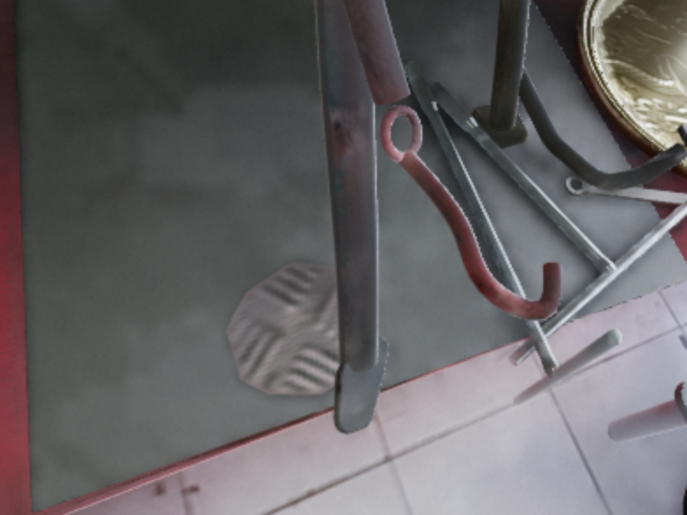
Seen from the camera, the metal wrench at 642,193 lies at a depth of 0.382 m.
Relative to the camera, the spot at pixel 584,352 sits at a depth of 0.280 m.
Of the spot at pixel 495,158 and the spot at pixel 642,20, the shallower in depth is the spot at pixel 495,158.
Of the spot at pixel 176,444 and the spot at pixel 596,121, the camera is closer to the spot at pixel 176,444.
From the viewpoint of this photo, the spot at pixel 42,472 is 0.328 m away.
The spot at pixel 584,352 lies at a distance from the metal wrench at 642,193 of about 0.167 m.
In this image, the depth of the spot at pixel 221,319 is roughly 0.358 m.
